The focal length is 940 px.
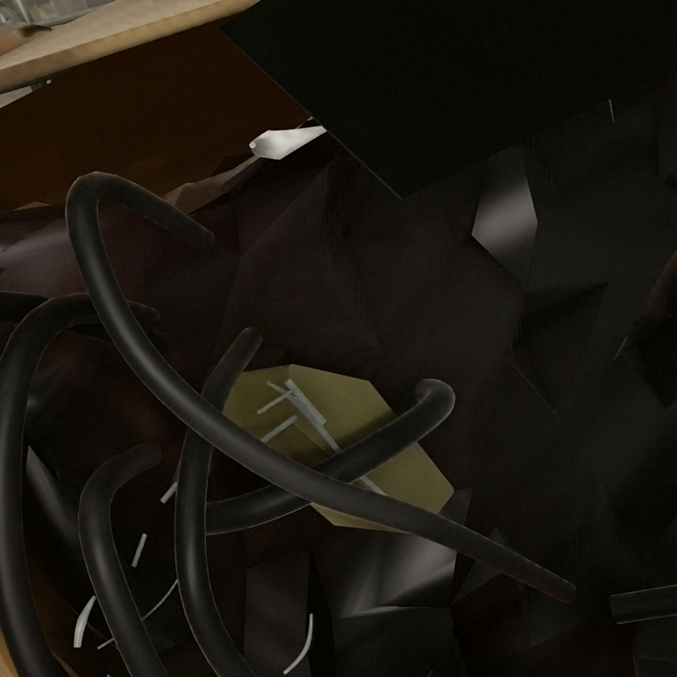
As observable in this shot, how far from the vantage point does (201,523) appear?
12.1 cm

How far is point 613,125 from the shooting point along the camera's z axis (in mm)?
298

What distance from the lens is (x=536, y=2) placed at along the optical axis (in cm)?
14.0

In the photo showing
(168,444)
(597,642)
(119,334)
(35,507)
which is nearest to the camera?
(119,334)

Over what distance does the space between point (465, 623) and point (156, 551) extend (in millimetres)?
90

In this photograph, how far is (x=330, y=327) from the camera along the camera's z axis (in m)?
0.23

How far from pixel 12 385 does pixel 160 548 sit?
3.74 inches

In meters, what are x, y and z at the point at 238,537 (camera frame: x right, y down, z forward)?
(-0.024, 0.048, 0.225)

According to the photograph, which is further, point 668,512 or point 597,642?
point 668,512

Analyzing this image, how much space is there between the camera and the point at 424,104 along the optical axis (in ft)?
0.51

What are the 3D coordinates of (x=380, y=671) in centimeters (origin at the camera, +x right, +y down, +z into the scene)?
(1.1, 8.4, 23.7)

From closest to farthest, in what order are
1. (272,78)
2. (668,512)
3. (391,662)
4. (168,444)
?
(272,78) < (168,444) < (391,662) < (668,512)

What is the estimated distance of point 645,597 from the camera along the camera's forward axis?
19.6 centimetres

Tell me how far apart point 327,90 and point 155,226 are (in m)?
0.07

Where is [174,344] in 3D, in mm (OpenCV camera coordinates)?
(-38, 1, 214)

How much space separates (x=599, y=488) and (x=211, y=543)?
12.6 cm

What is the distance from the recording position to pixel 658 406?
293 mm

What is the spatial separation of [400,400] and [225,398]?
0.358ft

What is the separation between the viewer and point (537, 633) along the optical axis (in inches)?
10.30

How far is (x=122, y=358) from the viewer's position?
0.662ft

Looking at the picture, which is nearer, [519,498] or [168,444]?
[168,444]

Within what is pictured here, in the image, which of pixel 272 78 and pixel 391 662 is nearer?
pixel 272 78

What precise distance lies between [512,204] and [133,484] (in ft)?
0.46
